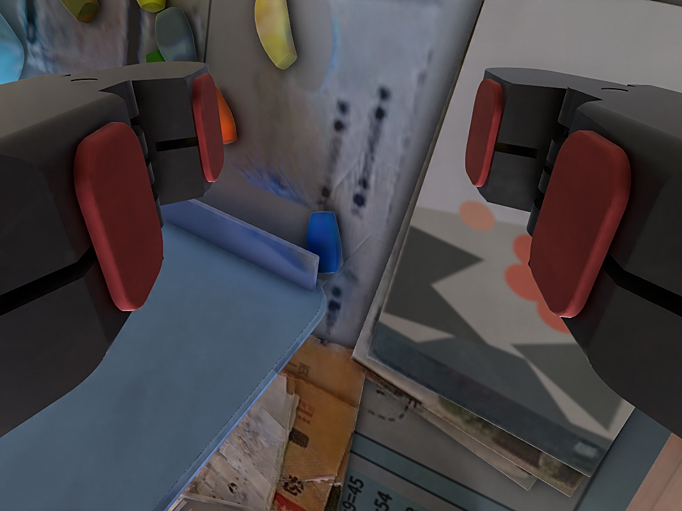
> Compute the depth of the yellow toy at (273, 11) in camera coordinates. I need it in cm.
Around 26.6 cm.
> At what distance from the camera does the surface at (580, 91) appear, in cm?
Around 9.8 cm.
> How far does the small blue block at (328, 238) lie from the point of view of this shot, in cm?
Around 28.7 cm.
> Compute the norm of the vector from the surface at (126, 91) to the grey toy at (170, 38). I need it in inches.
Around 9.8 in.
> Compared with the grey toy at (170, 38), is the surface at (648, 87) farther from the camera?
No.
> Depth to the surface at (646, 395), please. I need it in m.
Around 0.066 m.
